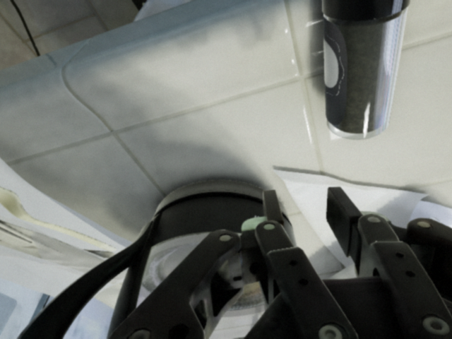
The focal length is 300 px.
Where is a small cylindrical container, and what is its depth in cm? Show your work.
Pixel: (360, 54)
Edge pixels: (324, 73), (397, 73)
Size in the image = 397 - 324 = 73 px
Real size ≈ 4.2 cm
Depth = focal length × real size / size in the image = 300 × 4.2 / 73 = 17.3 cm
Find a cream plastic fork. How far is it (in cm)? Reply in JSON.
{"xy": [20, 212], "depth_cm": 27.9}
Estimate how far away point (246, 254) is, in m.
0.118
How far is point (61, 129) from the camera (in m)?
0.233
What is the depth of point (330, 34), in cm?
16.2
